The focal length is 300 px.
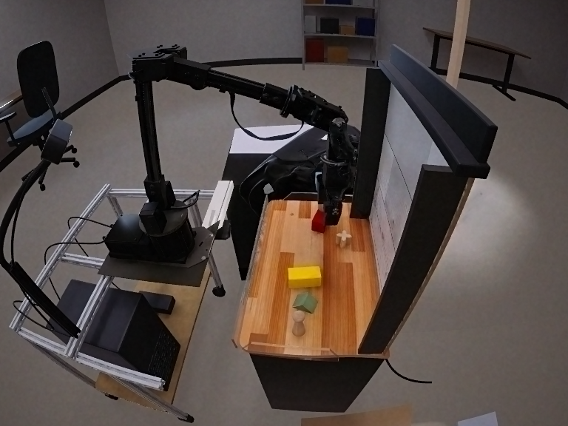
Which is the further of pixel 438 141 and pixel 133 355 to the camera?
pixel 133 355

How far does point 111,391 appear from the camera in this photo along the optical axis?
0.679 metres

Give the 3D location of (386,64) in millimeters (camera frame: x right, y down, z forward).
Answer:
(170, -246, 429)

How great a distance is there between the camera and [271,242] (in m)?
0.641

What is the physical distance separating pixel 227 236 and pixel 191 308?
1.303 feet

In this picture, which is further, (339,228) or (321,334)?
(339,228)

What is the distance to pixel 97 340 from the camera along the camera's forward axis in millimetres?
518

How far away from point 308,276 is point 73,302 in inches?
23.04

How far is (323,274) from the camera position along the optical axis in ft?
1.866

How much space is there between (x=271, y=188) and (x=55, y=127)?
25.39 inches

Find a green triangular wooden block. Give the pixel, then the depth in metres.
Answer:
[300,302], 0.506 metres

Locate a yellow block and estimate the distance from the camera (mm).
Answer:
[314,279], 531 mm

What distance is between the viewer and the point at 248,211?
96.7cm

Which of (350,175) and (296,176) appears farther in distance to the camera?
(296,176)

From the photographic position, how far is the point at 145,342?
61.3 centimetres

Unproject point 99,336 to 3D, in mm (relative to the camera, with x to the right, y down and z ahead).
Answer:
(-407, 273, 525)

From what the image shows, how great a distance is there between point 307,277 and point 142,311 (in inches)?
15.73

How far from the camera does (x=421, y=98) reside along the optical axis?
0.299 m

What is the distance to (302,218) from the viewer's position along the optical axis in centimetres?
69.5
